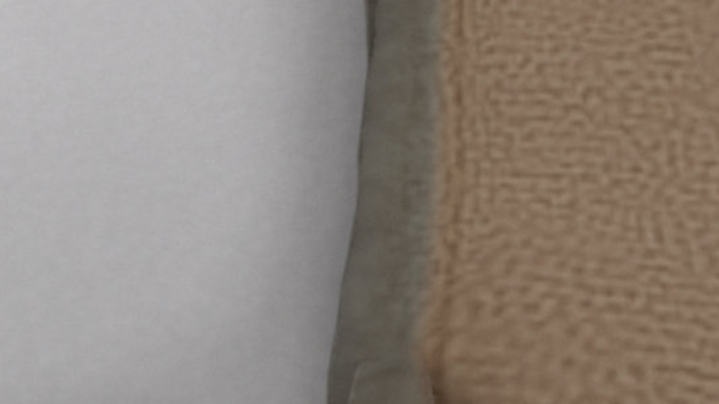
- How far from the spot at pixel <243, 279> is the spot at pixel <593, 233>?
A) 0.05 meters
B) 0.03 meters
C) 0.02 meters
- A
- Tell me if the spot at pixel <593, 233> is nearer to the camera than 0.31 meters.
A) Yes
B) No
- A
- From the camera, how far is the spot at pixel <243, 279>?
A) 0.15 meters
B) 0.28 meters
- A
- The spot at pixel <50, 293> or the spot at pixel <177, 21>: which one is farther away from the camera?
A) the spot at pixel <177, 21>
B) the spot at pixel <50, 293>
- A
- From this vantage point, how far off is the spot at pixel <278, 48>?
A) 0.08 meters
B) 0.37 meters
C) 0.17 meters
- C
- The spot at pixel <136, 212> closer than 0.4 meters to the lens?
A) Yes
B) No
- A
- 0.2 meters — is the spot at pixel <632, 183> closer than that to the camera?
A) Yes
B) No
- A
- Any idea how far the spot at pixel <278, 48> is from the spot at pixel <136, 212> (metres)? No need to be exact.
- 0.04 meters.
